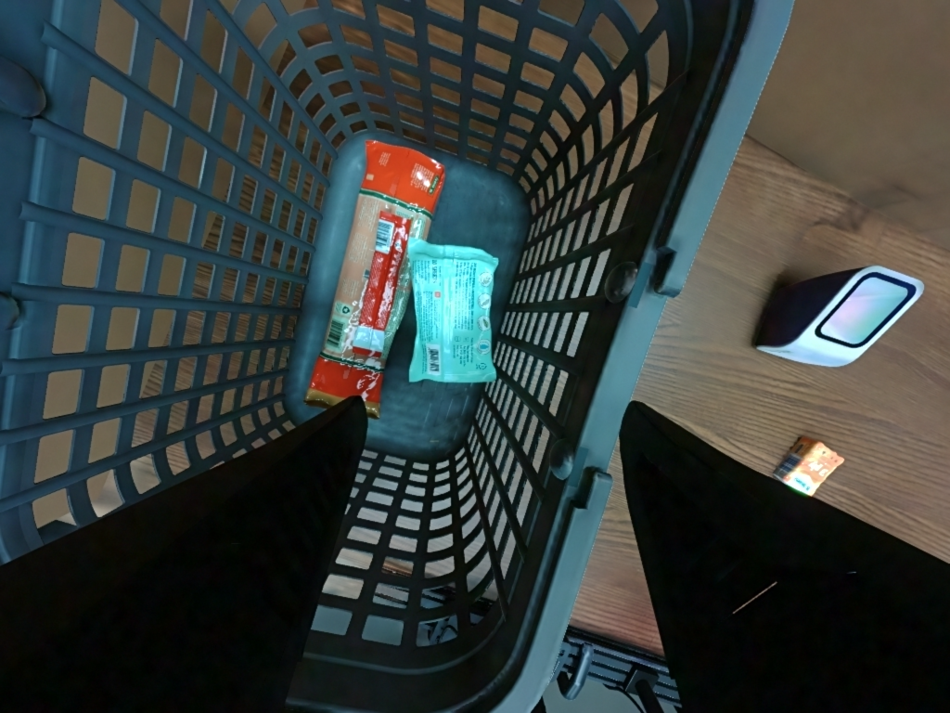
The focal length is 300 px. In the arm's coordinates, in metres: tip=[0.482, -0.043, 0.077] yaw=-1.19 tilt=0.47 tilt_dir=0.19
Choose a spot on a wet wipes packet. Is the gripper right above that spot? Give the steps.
Wet wipes packet: at (459, 286)
Where the gripper would land: (468, 353)
Gap right in the image ~ -0.009 m
Gap up in the image ~ 0.059 m
Image right, in the arm's axes = (cos(yaw), sin(yaw)) = (cos(-1.19), sin(-1.19)) = (0.372, -0.928)
Image up, in the arm's axes = (-sin(yaw), cos(yaw)) = (0.928, 0.372)
Move = gap right * image right + gap up * image up = -0.009 * (0.372, -0.928) + 0.059 * (0.928, 0.372) = (0.051, 0.030) m
Goal = tip + move = (0.482, -0.043) + (0.051, 0.030) = (0.533, -0.013) m
Length of the move = sqrt(0.051**2 + 0.030**2) = 0.059 m
Lined up (within 0.02 m)? 0.059 >= 0.02, so no
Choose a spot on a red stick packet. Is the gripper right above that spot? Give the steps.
Red stick packet: at (383, 275)
Where the gripper would land: (468, 353)
Gap right in the image ~ -0.089 m
Gap up in the image ~ 0.077 m
Image right, in the arm's axes = (cos(yaw), sin(yaw)) = (cos(-1.19), sin(-1.19)) = (0.372, -0.928)
Image up, in the arm's axes = (-sin(yaw), cos(yaw)) = (0.928, 0.372)
Move = gap right * image right + gap up * image up = -0.089 * (0.372, -0.928) + 0.077 * (0.928, 0.372) = (0.038, 0.111) m
Goal = tip + move = (0.482, -0.043) + (0.038, 0.111) = (0.520, 0.068) m
Length of the move = sqrt(0.038**2 + 0.111**2) = 0.117 m
Lined up (within 0.02 m)? 0.117 >= 0.02, so no
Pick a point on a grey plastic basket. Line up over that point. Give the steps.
Grey plastic basket: at (698, 105)
Where the gripper would land: (468, 353)
Gap right in the image ~ 0.091 m
Gap up in the image ~ 0.122 m
Image right, in the arm's axes = (cos(yaw), sin(yaw)) = (cos(-1.19), sin(-1.19)) = (0.372, -0.928)
Image up, in the arm's axes = (-sin(yaw), cos(yaw)) = (0.928, 0.372)
Move = gap right * image right + gap up * image up = 0.091 * (0.372, -0.928) + 0.122 * (0.928, 0.372) = (0.147, -0.039) m
Goal = tip + move = (0.482, -0.043) + (0.147, -0.039) = (0.629, -0.082) m
Length of the move = sqrt(0.147**2 + (-0.039)**2) = 0.152 m
Lined up already (within 0.02 m)? 0.152 >= 0.02, so no
